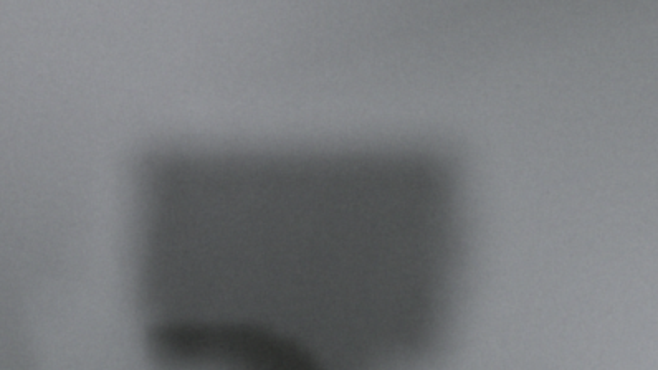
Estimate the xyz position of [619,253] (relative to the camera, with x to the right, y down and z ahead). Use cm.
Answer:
(4.2, 1.1, 9.4)

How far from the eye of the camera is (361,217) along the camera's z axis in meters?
0.086

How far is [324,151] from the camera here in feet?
0.275

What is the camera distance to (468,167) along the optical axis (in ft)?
0.288

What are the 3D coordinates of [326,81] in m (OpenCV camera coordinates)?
(-0.001, -0.014, 0.082)

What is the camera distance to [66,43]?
75 mm

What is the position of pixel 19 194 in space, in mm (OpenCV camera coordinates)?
(-43, 1, 77)

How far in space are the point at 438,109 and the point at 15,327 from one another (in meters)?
0.068

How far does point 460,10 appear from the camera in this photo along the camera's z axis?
0.276 feet

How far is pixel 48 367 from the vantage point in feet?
0.268

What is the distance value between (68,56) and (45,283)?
0.032 meters

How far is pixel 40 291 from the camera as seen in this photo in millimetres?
80

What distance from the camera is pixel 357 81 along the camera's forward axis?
0.083 meters

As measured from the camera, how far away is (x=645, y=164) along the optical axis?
92 mm

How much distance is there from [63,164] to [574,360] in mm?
82

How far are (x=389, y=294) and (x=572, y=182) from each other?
0.099 ft

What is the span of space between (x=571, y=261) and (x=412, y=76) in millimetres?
37
